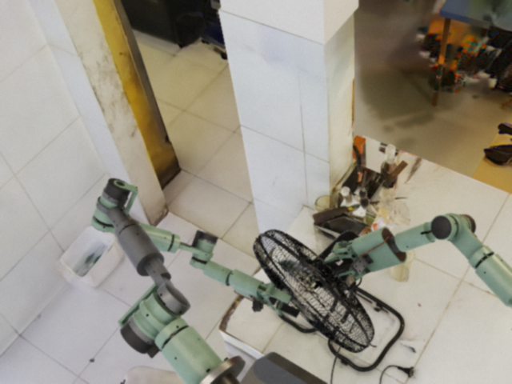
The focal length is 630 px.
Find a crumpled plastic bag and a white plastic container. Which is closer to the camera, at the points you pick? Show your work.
Crumpled plastic bag: at (392, 210), depth ≈ 188.3 cm
White plastic container: at (86, 251), depth ≈ 320.1 cm
Compare the depths: 188.3 < 320.1
Answer: crumpled plastic bag
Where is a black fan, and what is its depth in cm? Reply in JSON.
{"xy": [350, 283], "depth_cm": 171.1}
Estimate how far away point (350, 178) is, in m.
2.097
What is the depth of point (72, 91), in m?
2.664
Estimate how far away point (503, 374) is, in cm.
178.4
